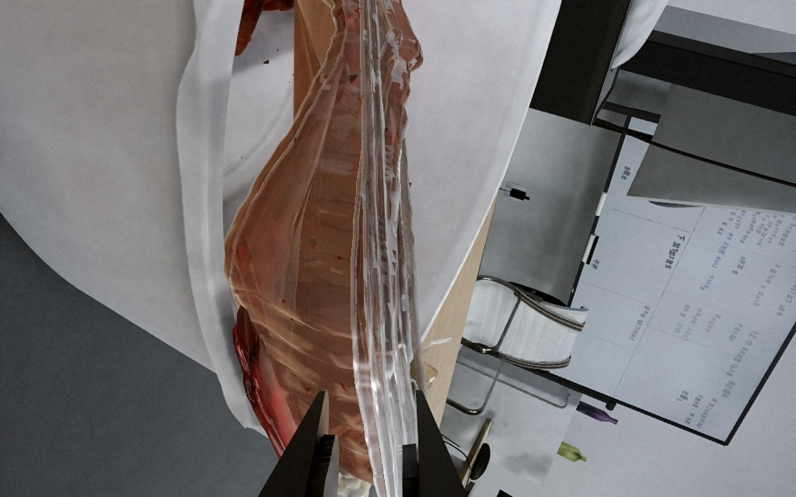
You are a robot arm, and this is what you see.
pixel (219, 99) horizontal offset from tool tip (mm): left by 21
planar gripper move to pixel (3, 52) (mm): left by 71, up by 41
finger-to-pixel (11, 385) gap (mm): 150
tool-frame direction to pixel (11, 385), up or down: down
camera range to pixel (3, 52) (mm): 120
